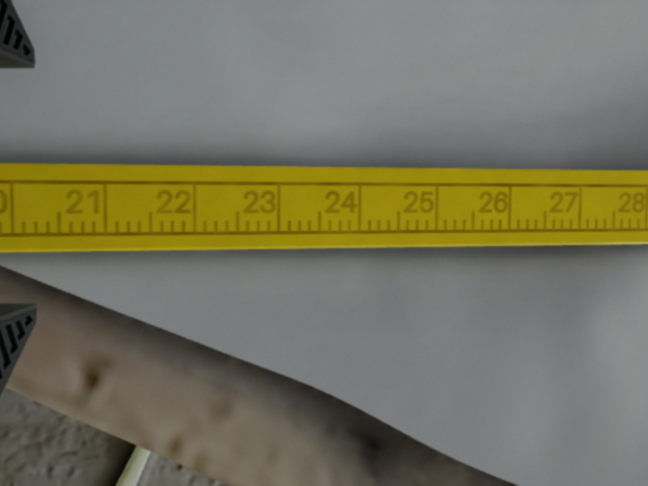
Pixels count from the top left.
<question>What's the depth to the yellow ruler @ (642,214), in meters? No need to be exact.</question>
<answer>0.29m</answer>
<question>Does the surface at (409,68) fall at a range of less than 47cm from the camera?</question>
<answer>yes</answer>
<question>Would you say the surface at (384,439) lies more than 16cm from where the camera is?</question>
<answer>yes</answer>
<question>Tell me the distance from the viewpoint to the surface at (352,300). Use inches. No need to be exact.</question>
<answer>11in</answer>
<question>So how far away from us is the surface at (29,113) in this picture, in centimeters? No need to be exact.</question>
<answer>24cm</answer>
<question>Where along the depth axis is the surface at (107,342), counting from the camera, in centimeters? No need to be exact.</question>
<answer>26cm</answer>
